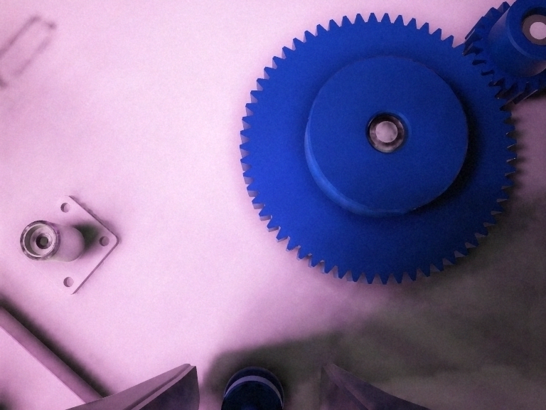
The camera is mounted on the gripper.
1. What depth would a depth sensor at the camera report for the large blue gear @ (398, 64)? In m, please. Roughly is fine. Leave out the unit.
0.11
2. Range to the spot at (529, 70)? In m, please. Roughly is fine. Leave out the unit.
0.12
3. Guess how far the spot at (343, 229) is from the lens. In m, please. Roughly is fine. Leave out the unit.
0.12
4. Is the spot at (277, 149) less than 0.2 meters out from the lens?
Yes
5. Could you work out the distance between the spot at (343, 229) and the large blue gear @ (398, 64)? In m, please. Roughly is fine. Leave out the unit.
0.04
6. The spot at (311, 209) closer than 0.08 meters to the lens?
No
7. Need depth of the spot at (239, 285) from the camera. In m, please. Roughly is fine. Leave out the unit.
0.13
